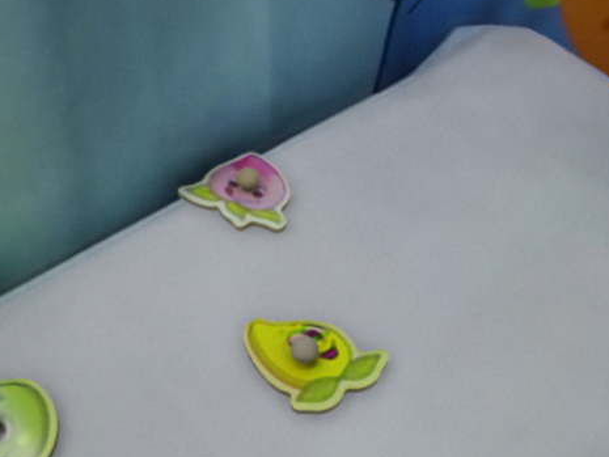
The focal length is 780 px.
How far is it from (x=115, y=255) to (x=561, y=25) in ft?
1.204

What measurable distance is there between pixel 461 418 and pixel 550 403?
4.3cm

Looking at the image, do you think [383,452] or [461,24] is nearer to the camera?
[383,452]

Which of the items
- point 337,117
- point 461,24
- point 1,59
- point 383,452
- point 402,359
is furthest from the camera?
point 461,24

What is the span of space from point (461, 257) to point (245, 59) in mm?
155

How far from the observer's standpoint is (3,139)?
33.4 centimetres

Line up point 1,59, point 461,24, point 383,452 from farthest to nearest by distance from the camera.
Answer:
point 461,24 > point 383,452 > point 1,59

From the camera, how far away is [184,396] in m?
0.346

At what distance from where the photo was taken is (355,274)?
39.3 centimetres

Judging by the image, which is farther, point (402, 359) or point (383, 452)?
point (402, 359)

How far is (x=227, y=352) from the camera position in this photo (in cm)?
36.1

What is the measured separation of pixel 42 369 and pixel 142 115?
0.127 metres

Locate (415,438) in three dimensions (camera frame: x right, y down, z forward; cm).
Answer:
(4.8, 9.1, 33.6)

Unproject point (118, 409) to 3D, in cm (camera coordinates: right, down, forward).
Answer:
(-8.1, 7.8, 34.1)

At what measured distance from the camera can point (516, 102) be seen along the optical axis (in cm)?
48.4

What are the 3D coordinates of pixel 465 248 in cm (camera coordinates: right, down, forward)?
(8.5, 1.0, 40.6)

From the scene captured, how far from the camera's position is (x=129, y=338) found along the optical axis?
36.4 centimetres

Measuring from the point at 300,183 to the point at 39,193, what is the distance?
0.455 ft

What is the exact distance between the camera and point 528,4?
1.797ft

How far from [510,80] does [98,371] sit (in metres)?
0.313

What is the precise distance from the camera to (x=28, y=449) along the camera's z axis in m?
0.324

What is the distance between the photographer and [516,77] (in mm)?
500

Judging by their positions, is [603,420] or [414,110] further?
[414,110]
